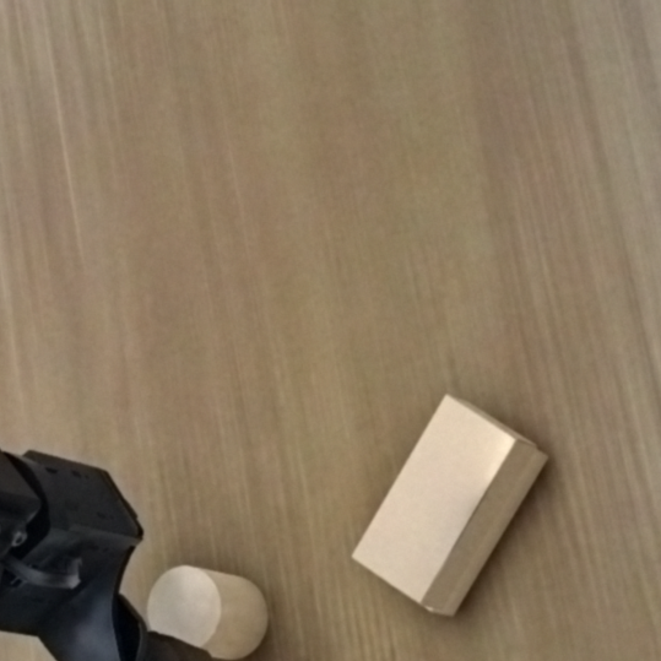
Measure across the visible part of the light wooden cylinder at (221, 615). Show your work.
True size ≈ 4.2 cm
Opposite edges: (148, 597), (267, 627)
Apparent size = √((267 − 148)² + (627 − 597)²) = 123 px
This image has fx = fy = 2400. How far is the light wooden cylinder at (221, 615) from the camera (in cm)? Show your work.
Depth = focal length × true size / apparent size = 2400 × 4.2 / 123 = 82.0 cm
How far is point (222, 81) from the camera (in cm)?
84.5
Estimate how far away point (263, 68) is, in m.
0.837
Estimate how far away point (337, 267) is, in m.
0.809
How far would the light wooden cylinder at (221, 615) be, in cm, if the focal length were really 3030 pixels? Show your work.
Depth = focal length × true size / apparent size = 3030 × 4.2 / 123 = 103.5 cm
